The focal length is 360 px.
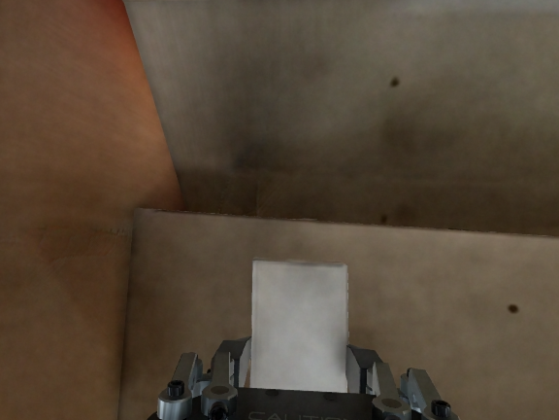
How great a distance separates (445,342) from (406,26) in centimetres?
28.7

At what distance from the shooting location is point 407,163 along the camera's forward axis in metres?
0.423

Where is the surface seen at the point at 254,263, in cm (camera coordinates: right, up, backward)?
(-1.5, -3.1, -20.6)

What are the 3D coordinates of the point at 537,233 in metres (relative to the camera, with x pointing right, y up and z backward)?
(0.327, -0.030, -0.474)

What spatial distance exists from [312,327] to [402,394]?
0.062 metres

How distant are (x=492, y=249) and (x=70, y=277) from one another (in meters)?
0.368

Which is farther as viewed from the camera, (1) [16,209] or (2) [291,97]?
(2) [291,97]

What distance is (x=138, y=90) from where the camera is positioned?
36.9 centimetres

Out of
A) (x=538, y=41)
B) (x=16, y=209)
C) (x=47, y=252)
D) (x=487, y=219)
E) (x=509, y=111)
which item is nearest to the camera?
(x=16, y=209)

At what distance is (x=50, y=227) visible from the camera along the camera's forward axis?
26.3 cm

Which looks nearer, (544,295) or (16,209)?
(16,209)

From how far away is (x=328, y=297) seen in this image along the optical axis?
0.657 ft

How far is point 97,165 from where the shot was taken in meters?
0.312

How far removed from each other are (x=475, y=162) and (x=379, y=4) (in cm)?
20.7

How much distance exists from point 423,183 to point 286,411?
380 mm

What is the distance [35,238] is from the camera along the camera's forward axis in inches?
9.80

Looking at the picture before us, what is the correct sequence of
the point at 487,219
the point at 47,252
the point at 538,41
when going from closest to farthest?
the point at 47,252, the point at 538,41, the point at 487,219

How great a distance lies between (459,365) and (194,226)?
28.3cm

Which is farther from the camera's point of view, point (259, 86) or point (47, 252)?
point (259, 86)

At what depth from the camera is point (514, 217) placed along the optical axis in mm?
460

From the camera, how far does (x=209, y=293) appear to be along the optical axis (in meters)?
0.367

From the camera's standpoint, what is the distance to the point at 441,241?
343 mm

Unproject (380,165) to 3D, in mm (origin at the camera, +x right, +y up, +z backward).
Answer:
(119, 53, -430)
